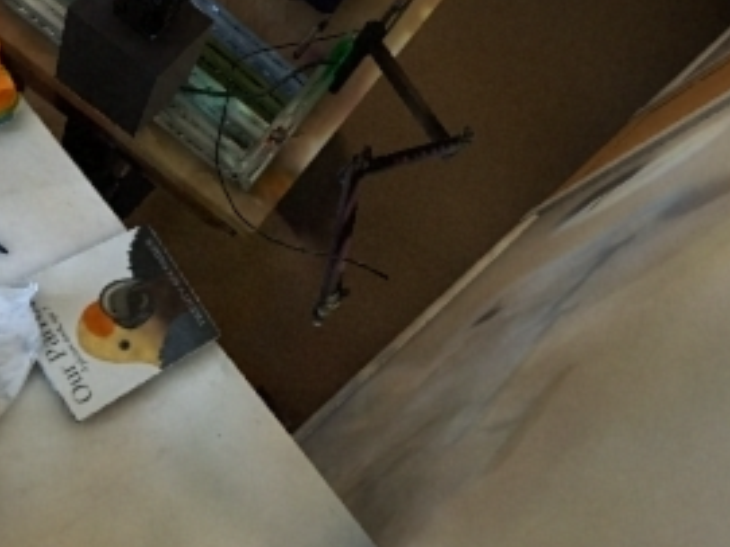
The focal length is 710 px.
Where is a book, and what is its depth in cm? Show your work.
Pixel: (84, 313)
Opposite edges: (35, 360), (179, 271)
Apparent span = sqrt((179 - 35)**2 + (360 - 271)**2) = 169 px
Physical span ~ 18.3 cm
Depth = focal length * physical span / apparent span = 710 * 18.3 / 169 = 76.9 cm
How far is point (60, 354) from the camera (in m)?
0.745
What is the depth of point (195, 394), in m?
0.806
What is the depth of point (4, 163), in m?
0.805
